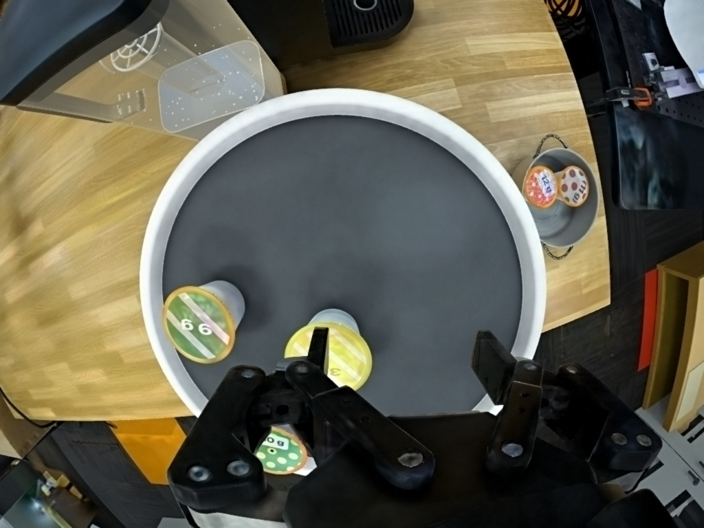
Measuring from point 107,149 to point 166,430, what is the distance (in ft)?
5.23

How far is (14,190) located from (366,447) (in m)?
0.78

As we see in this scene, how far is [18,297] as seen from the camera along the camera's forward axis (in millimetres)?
447

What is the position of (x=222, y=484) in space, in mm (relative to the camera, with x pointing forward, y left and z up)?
(58, 29, -49)

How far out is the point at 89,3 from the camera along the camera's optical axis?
0.241 ft

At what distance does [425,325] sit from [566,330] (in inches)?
53.27

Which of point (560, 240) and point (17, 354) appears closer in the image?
point (560, 240)

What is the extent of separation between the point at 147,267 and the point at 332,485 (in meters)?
0.21

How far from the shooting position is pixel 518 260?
0.692 ft

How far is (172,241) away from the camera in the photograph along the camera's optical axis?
214 millimetres

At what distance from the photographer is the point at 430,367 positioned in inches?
9.06

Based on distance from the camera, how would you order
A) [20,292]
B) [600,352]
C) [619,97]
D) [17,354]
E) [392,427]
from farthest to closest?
[600,352], [17,354], [20,292], [619,97], [392,427]

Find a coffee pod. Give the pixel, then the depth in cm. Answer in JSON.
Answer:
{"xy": [216, 321], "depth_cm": 17.9}

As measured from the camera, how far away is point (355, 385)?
186mm

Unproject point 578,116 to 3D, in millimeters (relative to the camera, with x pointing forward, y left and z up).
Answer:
(355, -321, 209)

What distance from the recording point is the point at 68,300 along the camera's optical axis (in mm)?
440

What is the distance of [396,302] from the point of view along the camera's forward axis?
21.9 centimetres

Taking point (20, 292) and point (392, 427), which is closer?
point (392, 427)
